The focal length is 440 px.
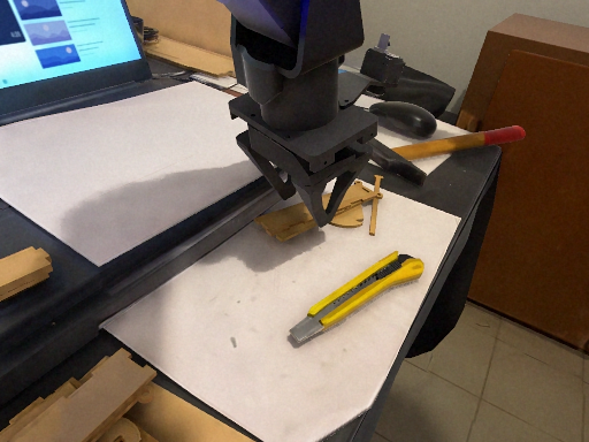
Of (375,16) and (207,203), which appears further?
(375,16)

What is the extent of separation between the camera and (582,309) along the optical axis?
1.295m

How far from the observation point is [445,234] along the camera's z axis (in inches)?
16.25

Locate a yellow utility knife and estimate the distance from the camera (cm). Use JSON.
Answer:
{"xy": [328, 309], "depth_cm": 30.6}

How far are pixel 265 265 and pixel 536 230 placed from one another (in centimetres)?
116.7

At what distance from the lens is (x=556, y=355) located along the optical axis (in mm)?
1380

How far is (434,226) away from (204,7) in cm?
59.9

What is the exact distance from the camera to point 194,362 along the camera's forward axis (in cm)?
26.5

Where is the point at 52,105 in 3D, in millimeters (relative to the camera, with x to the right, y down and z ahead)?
(-250, -120, 453)

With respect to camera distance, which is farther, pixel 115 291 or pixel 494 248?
pixel 494 248

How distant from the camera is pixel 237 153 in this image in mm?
422

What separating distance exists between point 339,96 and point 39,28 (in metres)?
0.331

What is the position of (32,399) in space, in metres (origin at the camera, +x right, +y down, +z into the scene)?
(-0.141, 0.096, 0.236)

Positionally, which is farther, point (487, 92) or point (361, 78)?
point (487, 92)

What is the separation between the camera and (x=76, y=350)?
0.263 m

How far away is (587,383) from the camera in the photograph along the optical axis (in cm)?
130.2

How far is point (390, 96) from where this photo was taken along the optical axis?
4.459 ft

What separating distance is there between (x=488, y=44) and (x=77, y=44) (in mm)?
1021

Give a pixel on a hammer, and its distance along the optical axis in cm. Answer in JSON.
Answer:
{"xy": [403, 155], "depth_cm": 51.8}
